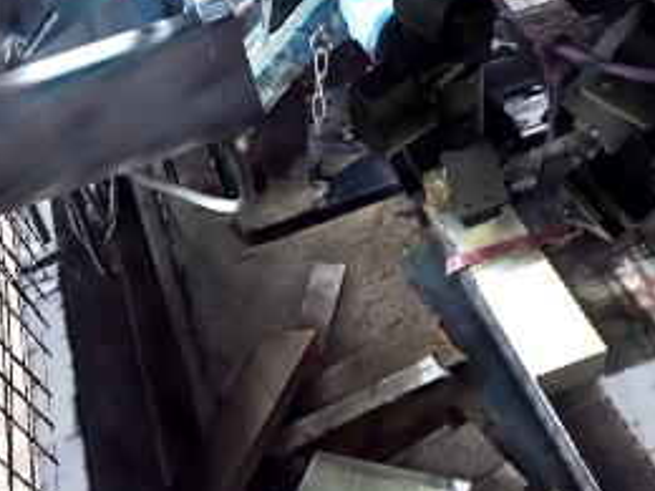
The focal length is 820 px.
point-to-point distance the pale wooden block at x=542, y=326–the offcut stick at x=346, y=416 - 204 millimetres
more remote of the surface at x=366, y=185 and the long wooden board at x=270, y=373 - the surface at x=366, y=185
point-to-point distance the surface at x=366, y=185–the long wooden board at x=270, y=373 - 329 millimetres
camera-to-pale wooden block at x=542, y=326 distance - 743 millimetres
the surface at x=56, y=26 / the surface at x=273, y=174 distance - 669 millimetres
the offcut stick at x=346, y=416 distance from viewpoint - 682 millimetres
